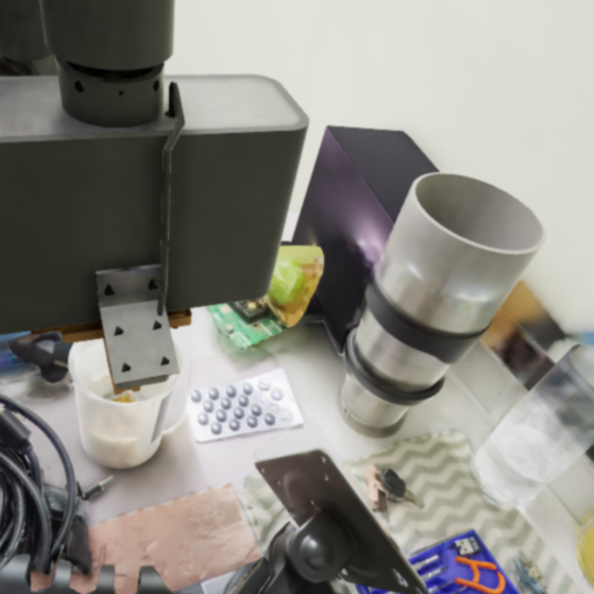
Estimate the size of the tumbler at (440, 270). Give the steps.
Actual span ≈ 23.1 cm
Endpoints: (349, 411), (496, 186)
Span in pixels = sqrt((496 - 349)^2 + (411 - 186)^2) = 269 px
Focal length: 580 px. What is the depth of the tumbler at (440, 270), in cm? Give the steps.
Depth = focal length * actual span / span in pixels = 580 * 23.1 / 269 = 49.8 cm
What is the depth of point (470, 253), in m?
0.39
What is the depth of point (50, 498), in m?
0.42
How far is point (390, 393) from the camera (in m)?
0.50
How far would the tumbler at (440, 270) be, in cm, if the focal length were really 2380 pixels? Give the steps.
Depth = focal length * actual span / span in pixels = 2380 * 23.1 / 269 = 204.4 cm
